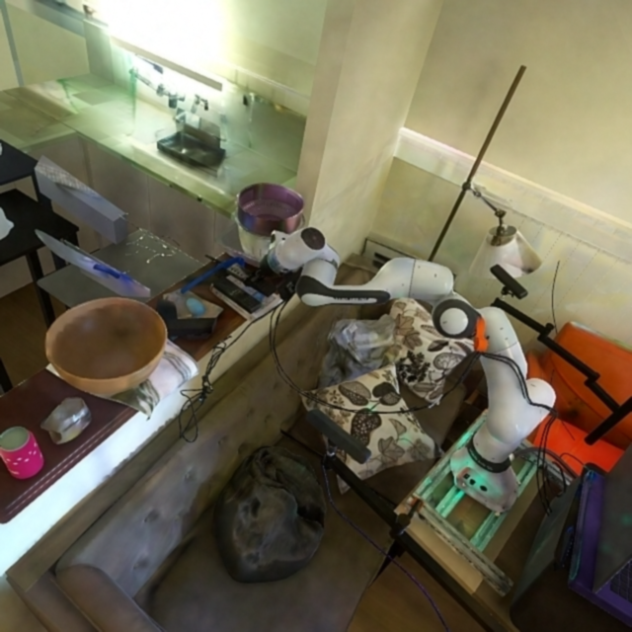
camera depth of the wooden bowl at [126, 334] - 1.26 meters
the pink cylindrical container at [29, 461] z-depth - 0.96 meters
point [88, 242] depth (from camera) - 2.93 meters
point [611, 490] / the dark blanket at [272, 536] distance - 0.98 meters
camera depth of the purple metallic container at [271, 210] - 1.69 meters
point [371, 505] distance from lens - 1.06 meters
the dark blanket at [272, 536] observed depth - 1.46 meters
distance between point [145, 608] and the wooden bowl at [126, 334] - 0.82 meters
